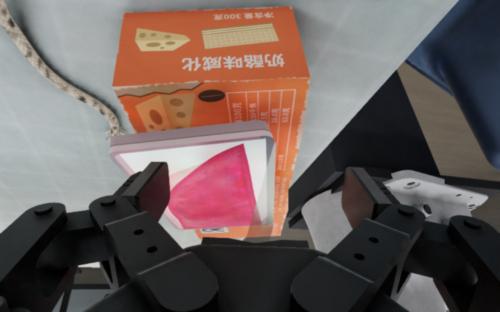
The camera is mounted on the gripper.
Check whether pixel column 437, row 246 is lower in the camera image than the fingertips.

Yep.

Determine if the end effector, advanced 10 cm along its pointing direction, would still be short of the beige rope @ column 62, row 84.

nope

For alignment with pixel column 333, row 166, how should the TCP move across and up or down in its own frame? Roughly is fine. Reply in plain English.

The gripper should go 8 cm to the right and 6 cm down.

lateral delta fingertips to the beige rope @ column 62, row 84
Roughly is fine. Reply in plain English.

Should be 12 cm to the left.

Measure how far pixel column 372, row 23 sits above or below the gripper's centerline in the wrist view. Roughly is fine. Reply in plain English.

A correction of 7 cm up.

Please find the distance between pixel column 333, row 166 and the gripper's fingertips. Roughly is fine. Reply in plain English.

roughly 19 cm

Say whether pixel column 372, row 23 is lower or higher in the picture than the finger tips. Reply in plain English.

Pixel column 372, row 23 is higher in the picture.

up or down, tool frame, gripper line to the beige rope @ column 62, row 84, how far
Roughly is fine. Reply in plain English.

About 4 cm up.

